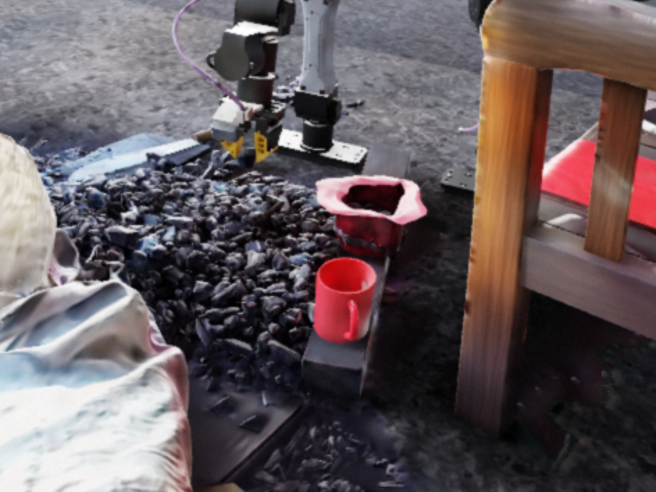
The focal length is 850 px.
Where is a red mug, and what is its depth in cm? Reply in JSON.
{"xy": [342, 324], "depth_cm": 114.5}
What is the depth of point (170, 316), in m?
1.17
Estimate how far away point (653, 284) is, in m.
0.90
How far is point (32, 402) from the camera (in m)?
0.84
